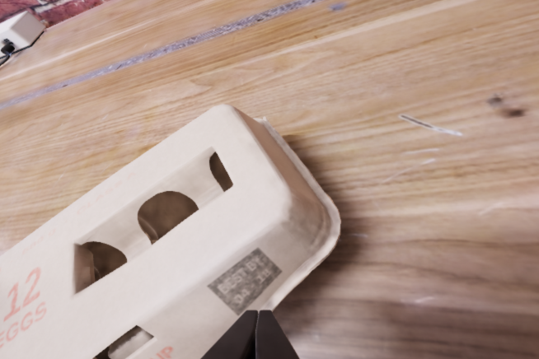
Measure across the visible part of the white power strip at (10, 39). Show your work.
Physical size ≈ 7.7 cm
Endpoints: (2, 22), (17, 52)
Size in pixels = √((17 − 2)² + (52 − 22)²) = 34 px
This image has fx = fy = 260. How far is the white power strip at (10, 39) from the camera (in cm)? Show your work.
Distance = focal length × physical size ÷ size in pixels = 260 × 7.7 ÷ 34 = 58.9 cm
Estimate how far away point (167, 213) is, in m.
0.183
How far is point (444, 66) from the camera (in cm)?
19.2
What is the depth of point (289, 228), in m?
0.105
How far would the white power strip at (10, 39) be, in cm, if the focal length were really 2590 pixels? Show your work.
Distance = focal length × physical size ÷ size in pixels = 2590 × 7.7 ÷ 34 = 586.6 cm
